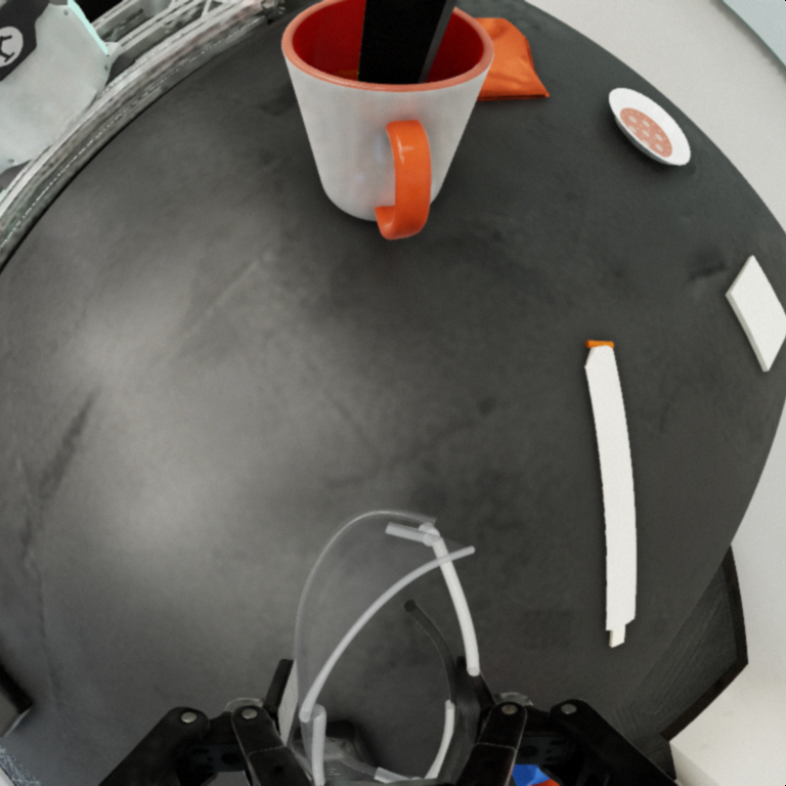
Question: Would moving the gripper 3 centimetres in its pointing direction leave it still before the white strip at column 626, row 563? Yes or no?
Answer: Yes

Question: How much do the fingers need to go left or right to get in line with the white strip? Tell me briefly.
Answer: Just about 16.4 centimetres right.

